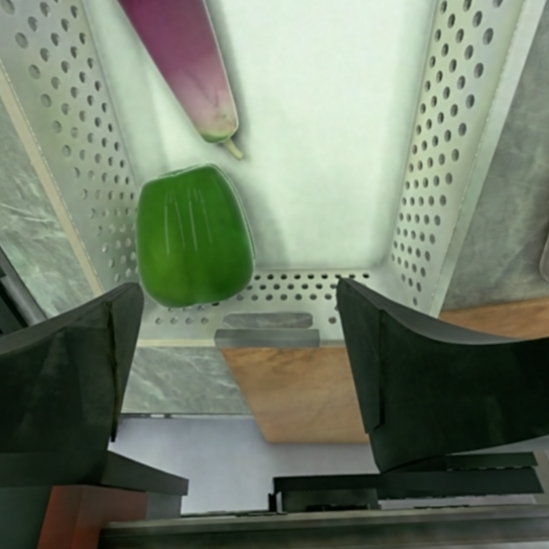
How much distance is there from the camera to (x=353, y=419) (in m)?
0.40

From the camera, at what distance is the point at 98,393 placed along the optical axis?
112mm

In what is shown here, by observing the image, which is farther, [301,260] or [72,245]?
[301,260]

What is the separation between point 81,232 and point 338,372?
0.887 feet

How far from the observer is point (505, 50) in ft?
0.45

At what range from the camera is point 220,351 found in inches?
13.83

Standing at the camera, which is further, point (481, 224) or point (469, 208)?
point (481, 224)

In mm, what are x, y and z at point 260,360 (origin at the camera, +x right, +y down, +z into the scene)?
(-15, 91, 346)

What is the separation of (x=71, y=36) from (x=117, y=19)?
0.03m

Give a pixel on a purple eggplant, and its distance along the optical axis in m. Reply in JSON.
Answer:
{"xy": [158, 18], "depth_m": 0.169}

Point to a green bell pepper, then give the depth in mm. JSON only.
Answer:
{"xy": [196, 221], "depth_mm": 196}

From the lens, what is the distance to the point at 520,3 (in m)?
0.13

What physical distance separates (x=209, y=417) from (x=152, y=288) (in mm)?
301

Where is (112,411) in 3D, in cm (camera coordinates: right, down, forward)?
(-6.1, 5.2, 12.2)

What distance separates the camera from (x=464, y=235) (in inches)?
6.95

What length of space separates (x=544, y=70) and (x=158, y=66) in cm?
21.5

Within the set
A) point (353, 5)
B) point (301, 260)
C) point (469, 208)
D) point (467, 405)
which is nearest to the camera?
point (467, 405)

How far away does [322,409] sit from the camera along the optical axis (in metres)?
0.39

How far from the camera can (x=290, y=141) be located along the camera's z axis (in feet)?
0.75
